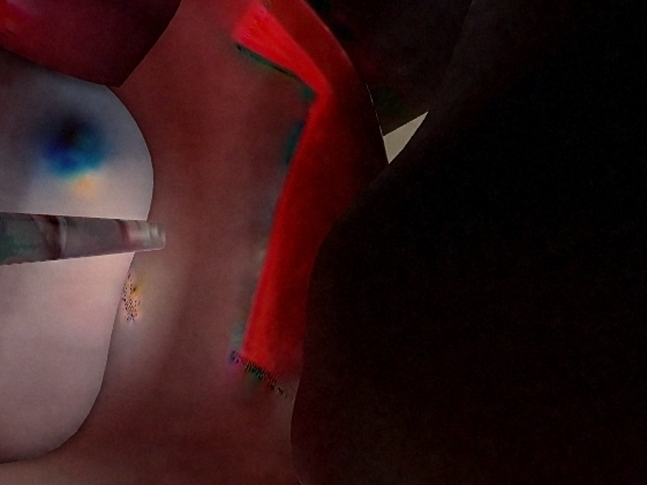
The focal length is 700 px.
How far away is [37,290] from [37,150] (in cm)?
9.5

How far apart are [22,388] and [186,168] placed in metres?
0.178

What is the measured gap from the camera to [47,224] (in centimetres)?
14.9

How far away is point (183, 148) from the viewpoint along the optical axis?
0.446 m

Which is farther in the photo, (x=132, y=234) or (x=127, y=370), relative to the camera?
(x=127, y=370)

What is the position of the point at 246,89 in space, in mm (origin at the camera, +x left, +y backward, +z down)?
(44, -381, -83)

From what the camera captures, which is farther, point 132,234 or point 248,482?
point 248,482

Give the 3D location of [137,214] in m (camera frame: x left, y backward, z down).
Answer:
(0.131, -0.477, -0.019)

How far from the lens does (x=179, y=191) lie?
45.0 centimetres

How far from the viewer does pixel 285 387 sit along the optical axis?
336mm

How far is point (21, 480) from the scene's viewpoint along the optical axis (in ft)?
1.235

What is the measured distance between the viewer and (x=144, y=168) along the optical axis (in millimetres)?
482

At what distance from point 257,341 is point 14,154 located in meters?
0.223

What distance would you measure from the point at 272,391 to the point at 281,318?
3.6 centimetres

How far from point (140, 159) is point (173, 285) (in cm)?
10.8

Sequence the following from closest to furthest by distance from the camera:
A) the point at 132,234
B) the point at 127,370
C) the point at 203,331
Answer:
the point at 132,234, the point at 203,331, the point at 127,370

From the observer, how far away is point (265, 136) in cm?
38.2

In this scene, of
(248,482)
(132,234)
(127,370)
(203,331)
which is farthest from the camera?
(127,370)

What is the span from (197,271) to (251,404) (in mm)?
98

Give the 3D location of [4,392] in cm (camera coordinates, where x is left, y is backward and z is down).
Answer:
(20.7, -43.4, 9.7)

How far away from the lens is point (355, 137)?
0.331 meters

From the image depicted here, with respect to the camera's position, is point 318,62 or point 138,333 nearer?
point 318,62

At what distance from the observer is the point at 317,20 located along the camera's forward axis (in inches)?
12.33
